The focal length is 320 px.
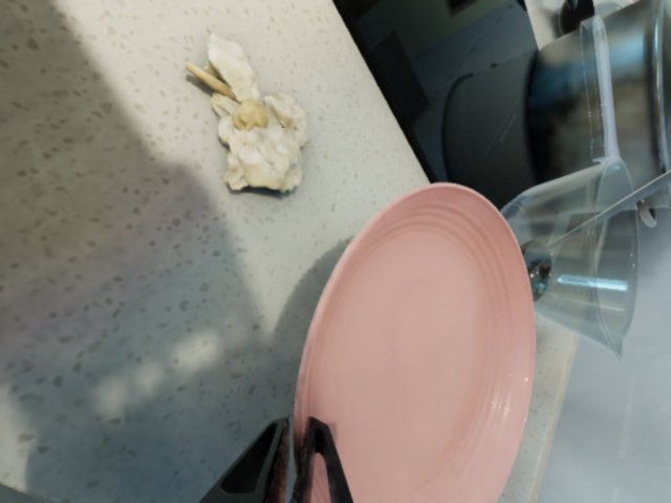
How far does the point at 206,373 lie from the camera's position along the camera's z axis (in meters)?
0.160

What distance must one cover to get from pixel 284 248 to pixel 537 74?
15.33 inches

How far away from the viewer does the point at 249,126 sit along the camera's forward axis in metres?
0.163

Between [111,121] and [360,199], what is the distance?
14.4 cm

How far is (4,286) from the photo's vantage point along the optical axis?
0.383 feet

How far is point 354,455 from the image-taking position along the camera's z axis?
15.8 cm

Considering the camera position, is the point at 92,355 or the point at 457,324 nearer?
the point at 92,355

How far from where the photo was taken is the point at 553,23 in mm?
467

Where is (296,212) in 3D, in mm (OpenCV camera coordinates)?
(-23, -23, 194)

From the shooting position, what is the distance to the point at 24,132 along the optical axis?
0.120m

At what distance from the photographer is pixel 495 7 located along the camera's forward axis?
0.339 metres

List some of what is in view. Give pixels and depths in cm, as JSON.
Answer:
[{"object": "ladle", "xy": [635, 197], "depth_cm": 32.2}, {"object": "clear glass pot", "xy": [565, 260], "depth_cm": 25.8}]

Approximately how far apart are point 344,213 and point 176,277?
0.110 m

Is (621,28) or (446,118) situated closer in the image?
(446,118)

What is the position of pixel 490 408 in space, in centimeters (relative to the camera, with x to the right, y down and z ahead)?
(10.9, 11.0, 22.8)

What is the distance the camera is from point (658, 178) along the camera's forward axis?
12.41 inches

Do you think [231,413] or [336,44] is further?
[336,44]

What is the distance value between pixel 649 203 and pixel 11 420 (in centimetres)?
54.9
